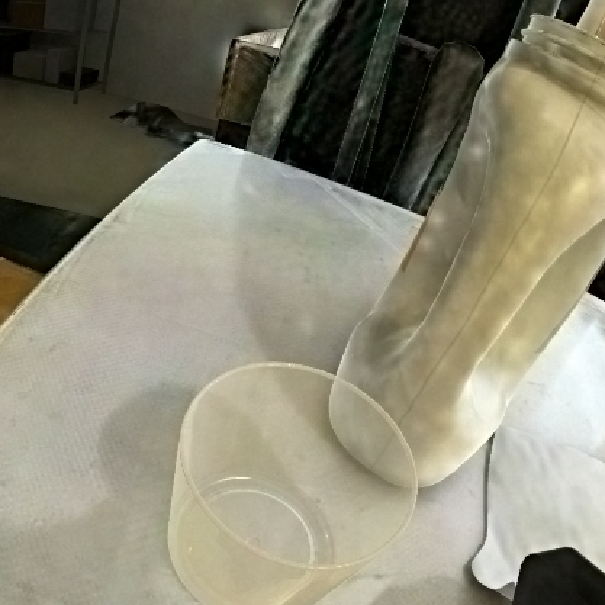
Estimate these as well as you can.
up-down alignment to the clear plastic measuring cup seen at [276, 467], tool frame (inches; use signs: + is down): 0.8
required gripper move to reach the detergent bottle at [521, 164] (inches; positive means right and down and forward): (3.4, -3.3, 2.6)
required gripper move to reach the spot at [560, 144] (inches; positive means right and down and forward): (3.9, -3.6, 2.5)
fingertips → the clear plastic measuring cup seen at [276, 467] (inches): 4.6
